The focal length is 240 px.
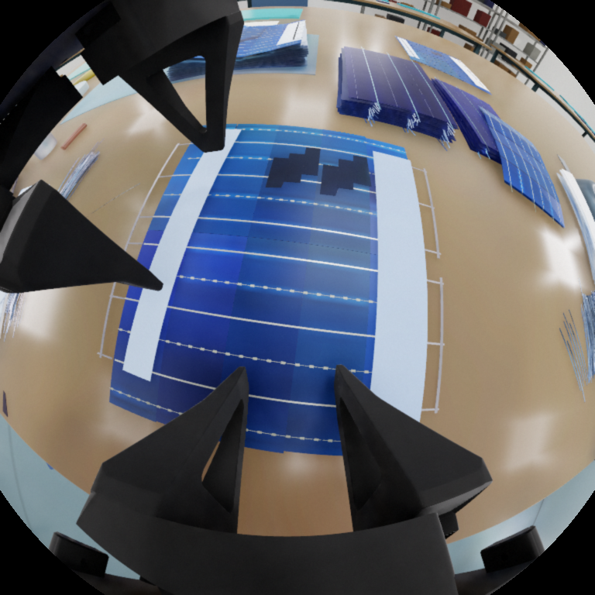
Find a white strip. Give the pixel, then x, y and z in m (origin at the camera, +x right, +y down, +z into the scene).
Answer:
[410, 304], at (0.061, 0.004, 0.122)

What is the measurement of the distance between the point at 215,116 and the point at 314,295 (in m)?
0.11

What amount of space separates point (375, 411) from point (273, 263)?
0.09 metres

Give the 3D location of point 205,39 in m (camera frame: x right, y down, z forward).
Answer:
(-0.037, -0.105, 0.054)

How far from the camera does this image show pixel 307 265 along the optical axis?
5.01 inches

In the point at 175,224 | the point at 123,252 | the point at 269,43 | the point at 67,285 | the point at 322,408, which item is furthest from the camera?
the point at 269,43

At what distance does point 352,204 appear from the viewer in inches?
5.47

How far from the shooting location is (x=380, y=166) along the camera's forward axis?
148 mm

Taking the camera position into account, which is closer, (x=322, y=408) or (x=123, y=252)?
(x=123, y=252)

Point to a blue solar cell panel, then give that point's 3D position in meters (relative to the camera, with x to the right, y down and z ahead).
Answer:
(272, 314), at (-0.012, 0.008, 0.120)

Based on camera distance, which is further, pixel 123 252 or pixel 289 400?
pixel 289 400

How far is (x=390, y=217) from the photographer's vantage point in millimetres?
136

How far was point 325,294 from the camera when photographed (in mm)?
123

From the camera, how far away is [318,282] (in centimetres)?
12.5

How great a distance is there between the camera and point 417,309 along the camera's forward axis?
0.12 m

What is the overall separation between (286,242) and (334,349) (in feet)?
0.20

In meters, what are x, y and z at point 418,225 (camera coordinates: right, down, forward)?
(0.076, -0.045, 0.136)

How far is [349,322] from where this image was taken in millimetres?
120

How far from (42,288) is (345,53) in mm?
360
